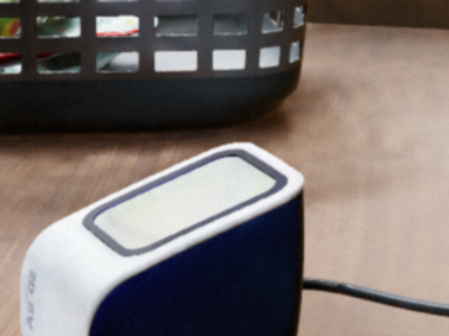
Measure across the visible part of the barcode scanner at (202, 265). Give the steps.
Physical span ≈ 13.3 cm
Opposite edges: (20, 296), (304, 248)
Span in the image = √((304 − 20)² + (296 − 248)²) = 288 px
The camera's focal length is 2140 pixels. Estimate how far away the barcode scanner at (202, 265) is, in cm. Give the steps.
Depth = focal length × physical span / span in the image = 2140 × 13.3 / 288 = 98.8 cm
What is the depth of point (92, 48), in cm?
132.0
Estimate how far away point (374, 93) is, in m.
1.495
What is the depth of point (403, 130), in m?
1.395
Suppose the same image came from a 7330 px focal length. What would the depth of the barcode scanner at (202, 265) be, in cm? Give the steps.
Depth = focal length × physical span / span in the image = 7330 × 13.3 / 288 = 338.5 cm
